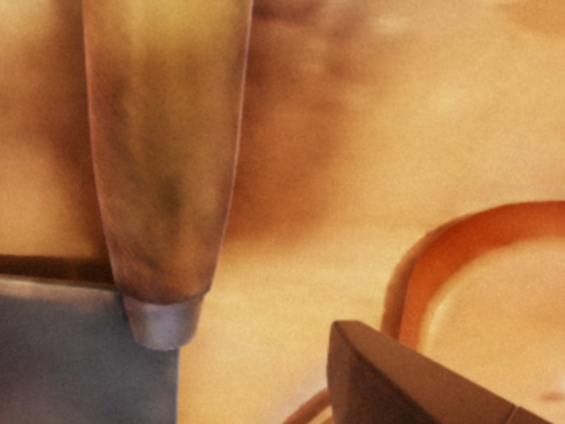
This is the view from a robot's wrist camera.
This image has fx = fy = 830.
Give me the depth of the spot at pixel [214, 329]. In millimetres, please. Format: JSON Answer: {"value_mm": 210}
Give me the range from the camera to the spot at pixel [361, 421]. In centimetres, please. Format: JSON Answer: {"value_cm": 10.4}
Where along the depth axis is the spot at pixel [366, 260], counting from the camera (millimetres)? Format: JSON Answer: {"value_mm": 199}
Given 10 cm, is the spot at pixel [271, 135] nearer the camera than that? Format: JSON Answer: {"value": false}
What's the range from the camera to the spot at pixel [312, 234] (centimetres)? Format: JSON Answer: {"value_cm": 19.3}
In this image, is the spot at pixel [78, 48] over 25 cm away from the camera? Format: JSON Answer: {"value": false}
